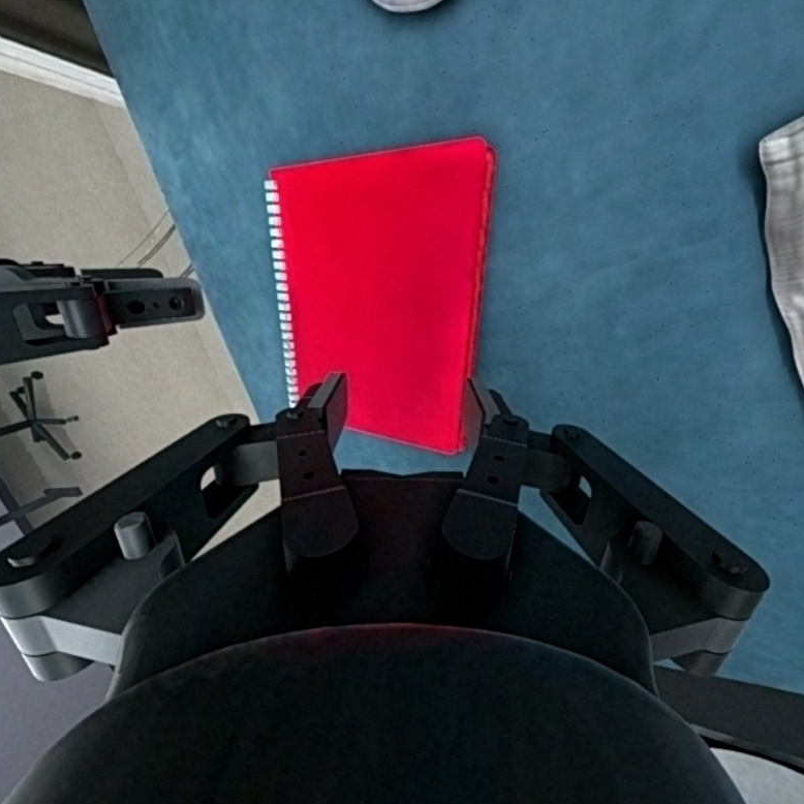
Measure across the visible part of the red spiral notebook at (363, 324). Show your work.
True size ≈ 21.3 cm
Opposite edges: (353, 428), (382, 152)
Size in the image = √((382 - 353)² + (428 - 152)²) = 278 px
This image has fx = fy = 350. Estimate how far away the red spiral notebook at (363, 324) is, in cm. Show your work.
Depth = focal length · true size / size in the image = 350 · 21.3 / 278 = 26.8 cm
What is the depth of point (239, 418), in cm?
10.5
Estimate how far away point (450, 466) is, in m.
0.301
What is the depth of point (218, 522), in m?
0.095
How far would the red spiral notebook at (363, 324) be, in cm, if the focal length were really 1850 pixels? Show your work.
Depth = focal length · true size / size in the image = 1850 · 21.3 / 278 = 141.7 cm
